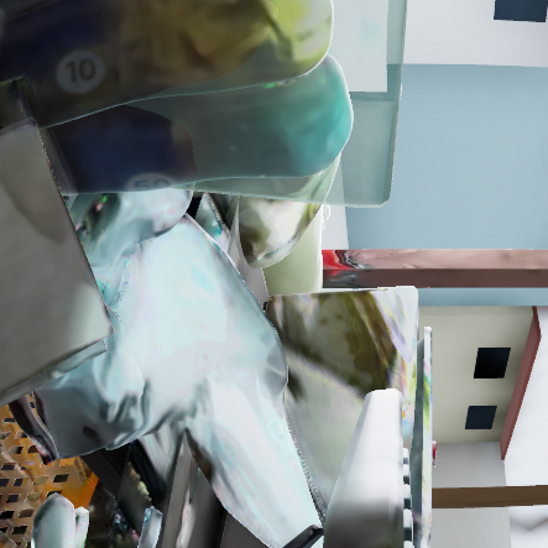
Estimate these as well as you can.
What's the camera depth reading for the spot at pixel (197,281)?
Close to 47.6 cm.
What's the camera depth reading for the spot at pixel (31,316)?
Close to 33.0 cm.
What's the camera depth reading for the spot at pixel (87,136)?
Close to 36.2 cm.
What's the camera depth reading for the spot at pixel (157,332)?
Close to 43.6 cm.
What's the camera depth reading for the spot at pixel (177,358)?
Close to 43.4 cm.
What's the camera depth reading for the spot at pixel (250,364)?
Close to 44.4 cm.
